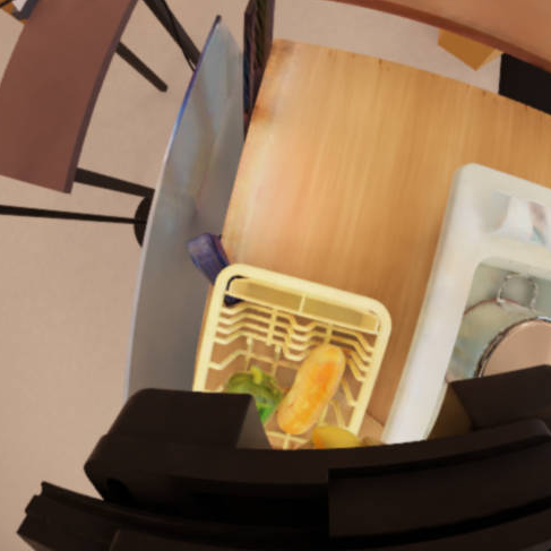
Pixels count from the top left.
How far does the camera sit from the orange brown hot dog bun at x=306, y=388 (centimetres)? roughly 27.0 cm
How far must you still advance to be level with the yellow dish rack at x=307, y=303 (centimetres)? roughly 15.4 cm
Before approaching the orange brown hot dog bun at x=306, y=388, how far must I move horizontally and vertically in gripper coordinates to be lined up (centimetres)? left 1.8 cm, then down 6.7 cm
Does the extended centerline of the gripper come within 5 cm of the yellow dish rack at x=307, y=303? yes
